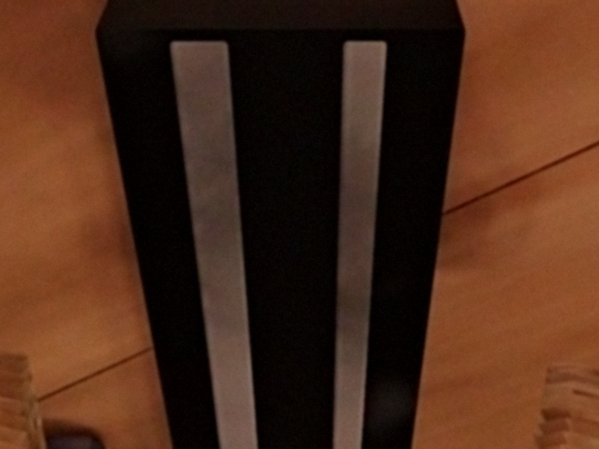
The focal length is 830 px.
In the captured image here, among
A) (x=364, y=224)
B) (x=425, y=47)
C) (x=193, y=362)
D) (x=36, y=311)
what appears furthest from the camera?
(x=36, y=311)

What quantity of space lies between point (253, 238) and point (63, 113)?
0.050 m

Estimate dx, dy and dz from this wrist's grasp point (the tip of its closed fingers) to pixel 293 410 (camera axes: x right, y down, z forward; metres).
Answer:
(0.000, 0.007, 0.003)

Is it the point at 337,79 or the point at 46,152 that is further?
the point at 46,152

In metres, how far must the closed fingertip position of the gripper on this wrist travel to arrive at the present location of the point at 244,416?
0.014

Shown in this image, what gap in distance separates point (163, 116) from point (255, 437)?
85mm

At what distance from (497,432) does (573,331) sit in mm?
44

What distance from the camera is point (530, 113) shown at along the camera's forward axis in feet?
0.540

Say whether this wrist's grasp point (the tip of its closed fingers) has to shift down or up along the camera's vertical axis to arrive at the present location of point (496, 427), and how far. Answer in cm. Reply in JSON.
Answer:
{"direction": "down", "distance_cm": 2.4}

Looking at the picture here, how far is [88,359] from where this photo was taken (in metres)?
0.214

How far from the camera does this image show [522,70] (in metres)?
0.158

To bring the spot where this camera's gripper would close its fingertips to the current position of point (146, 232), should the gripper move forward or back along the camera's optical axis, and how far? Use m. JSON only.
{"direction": "back", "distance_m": 0.030}

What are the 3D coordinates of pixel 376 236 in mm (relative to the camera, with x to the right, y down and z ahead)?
(14, 2, 146)

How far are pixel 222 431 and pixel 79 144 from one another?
0.069 meters

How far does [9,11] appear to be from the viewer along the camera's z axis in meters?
0.152

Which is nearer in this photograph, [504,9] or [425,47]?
[425,47]

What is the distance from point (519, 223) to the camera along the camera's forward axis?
0.600 ft

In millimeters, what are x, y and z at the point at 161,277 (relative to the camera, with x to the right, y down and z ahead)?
(-25, 10, 154)

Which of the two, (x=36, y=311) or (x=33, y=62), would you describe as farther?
(x=36, y=311)

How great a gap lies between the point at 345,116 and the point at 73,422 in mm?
143

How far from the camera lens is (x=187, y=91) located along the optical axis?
0.127 meters

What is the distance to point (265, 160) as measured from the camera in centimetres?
13.6

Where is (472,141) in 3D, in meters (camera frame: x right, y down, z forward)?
(0.035, -0.017, 0.169)

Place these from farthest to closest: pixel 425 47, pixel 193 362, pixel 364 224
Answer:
pixel 193 362 > pixel 364 224 > pixel 425 47

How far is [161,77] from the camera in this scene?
126 mm

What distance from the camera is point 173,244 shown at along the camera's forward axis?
148 millimetres

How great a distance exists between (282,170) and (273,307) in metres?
0.032
